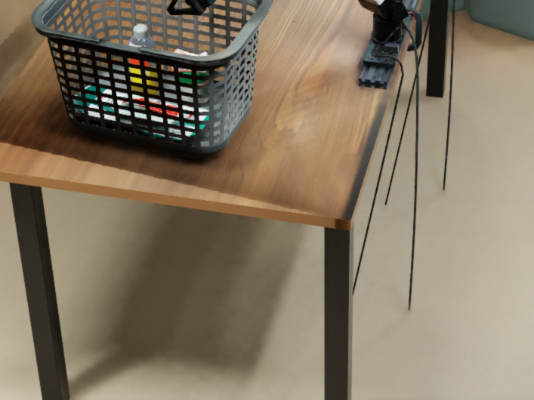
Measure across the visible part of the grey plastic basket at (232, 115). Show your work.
Actual size ≈ 43.7 cm
Edge pixels: (41, 35), (254, 77)
Size in the image = √((254 − 41)² + (77 − 35)²) = 217 px
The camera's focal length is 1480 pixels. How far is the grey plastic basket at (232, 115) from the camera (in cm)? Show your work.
Distance = focal length × actual size ÷ size in the image = 1480 × 43.7 ÷ 217 = 298.0 cm
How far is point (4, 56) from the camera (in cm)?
320.2
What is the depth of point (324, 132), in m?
3.020
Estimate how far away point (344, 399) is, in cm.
313.5
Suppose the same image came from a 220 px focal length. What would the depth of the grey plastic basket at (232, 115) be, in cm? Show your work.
Distance = focal length × actual size ÷ size in the image = 220 × 43.7 ÷ 217 = 44.3 cm
